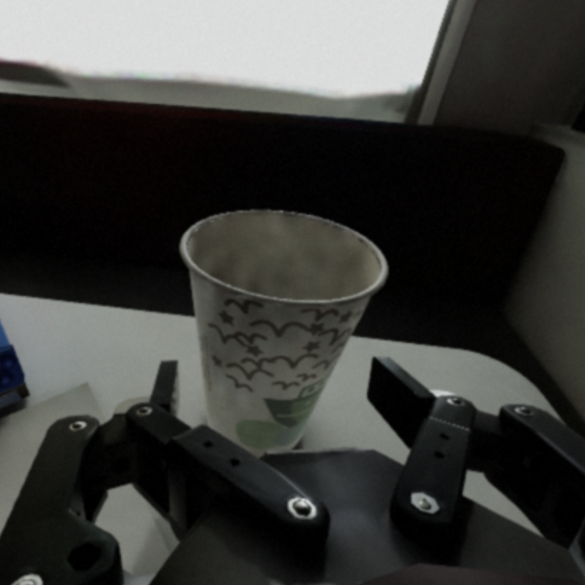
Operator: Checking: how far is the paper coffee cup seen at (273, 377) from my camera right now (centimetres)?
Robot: 15.1
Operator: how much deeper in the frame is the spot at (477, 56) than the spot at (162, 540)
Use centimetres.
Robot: 75.0
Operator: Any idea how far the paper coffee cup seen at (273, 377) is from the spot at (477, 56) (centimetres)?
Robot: 97.0
